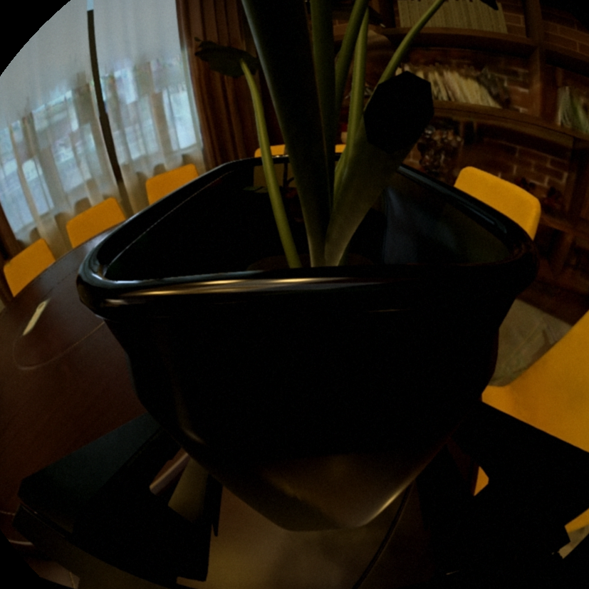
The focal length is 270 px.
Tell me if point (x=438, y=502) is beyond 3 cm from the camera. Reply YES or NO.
YES
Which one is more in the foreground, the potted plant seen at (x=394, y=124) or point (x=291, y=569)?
potted plant seen at (x=394, y=124)
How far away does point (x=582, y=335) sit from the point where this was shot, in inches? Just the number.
11.9
